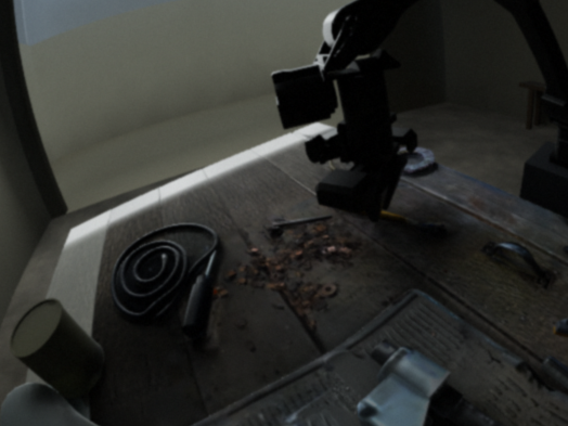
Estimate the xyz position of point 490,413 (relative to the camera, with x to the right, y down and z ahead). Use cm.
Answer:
(16.0, 16.4, 16.1)

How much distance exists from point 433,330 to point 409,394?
9.3 cm

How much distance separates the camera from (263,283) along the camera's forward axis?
0.370 m

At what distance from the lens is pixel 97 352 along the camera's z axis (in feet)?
0.972

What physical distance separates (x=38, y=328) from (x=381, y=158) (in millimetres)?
451

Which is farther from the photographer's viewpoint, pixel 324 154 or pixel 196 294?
pixel 324 154

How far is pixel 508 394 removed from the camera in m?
0.166

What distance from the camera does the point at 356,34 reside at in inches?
9.79

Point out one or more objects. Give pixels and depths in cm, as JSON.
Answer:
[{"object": "olive tin", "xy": [84, 362], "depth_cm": 26.7}, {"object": "black coil", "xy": [145, 294], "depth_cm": 37.3}, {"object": "metal pull handle", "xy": [489, 247], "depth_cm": 30.5}]

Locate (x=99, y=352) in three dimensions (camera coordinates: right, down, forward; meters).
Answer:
(-0.232, 0.180, 0.302)

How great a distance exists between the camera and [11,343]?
0.228 meters

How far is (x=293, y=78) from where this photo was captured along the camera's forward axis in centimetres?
30.3

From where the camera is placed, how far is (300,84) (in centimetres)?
29.8

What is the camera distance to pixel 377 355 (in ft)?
0.701

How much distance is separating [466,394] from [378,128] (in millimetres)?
280

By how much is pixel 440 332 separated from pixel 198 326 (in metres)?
0.246

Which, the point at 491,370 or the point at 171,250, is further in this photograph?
the point at 171,250

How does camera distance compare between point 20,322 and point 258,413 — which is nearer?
point 258,413
